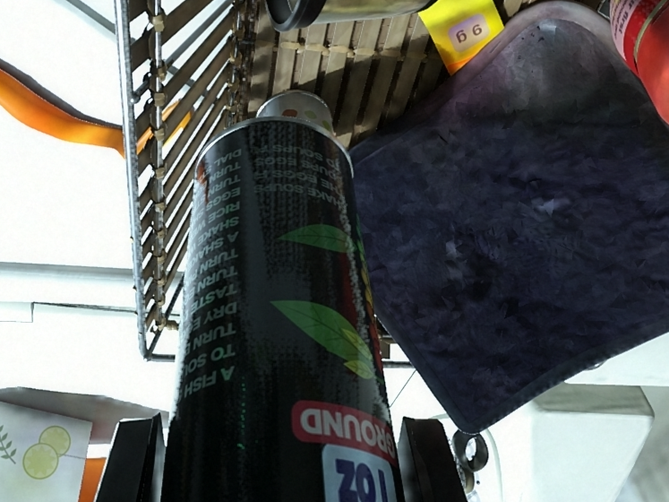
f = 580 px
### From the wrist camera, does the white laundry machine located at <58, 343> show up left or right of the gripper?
Left.

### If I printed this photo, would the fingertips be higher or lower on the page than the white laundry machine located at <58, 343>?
Lower.

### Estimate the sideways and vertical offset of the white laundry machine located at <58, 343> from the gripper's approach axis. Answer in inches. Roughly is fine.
Left: 7 in; down: 9 in.

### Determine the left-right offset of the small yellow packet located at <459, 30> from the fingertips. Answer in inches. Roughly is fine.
Right: 3 in.

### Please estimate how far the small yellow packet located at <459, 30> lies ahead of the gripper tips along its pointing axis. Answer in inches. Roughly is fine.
8 in.

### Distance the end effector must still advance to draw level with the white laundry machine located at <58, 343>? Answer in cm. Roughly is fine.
25 cm.

